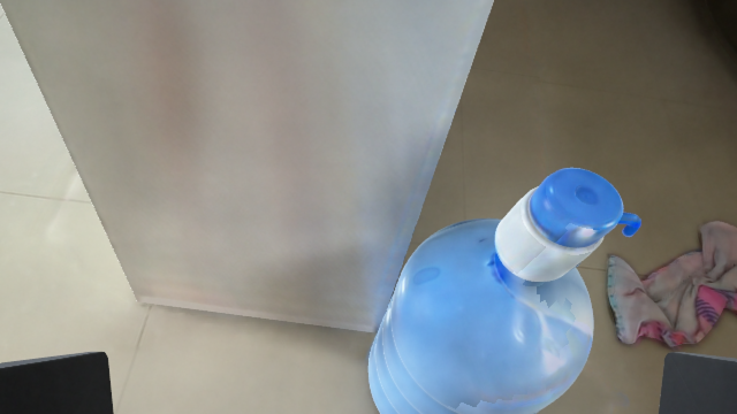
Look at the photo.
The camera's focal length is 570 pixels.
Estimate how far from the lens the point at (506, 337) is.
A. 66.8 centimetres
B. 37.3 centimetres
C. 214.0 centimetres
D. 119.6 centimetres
A. 66.8 centimetres
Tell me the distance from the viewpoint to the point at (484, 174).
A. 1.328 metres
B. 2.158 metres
A. 1.328 metres
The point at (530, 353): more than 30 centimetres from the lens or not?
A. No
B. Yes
B. Yes
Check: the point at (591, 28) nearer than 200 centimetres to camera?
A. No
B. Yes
B. Yes
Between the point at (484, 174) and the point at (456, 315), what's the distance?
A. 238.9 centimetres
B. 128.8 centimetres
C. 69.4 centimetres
C. 69.4 centimetres
